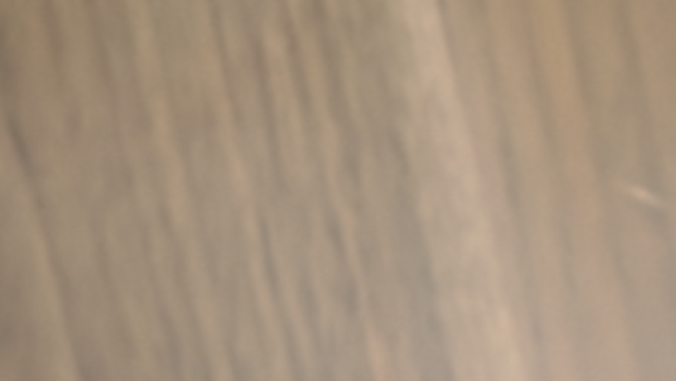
Q1. please estimate depth for the point at column 430, row 61
Report lengths in centimetres.
A1. Looks like 39.6 cm.

Q2. the point at column 123, row 125 further than 90 cm from cam
(Y/N)
A2. N

Q3. Please compute the straight-line distance between the point at column 123, row 125 and the point at column 430, row 61. Report lengths in centimetres.
A3. They're about 4.2 cm apart.

Q4. Find the depth of the point at column 382, row 283. Report lengths in centimetres.
A4. Looks like 38.9 cm.

Q5. At what distance from the camera does the point at column 562, row 250 appear, in centimetres?
A5. Around 39.0 cm.

Q6. Quick one: depth of the point at column 564, row 331, in centimetres?
A6. About 38.7 cm.

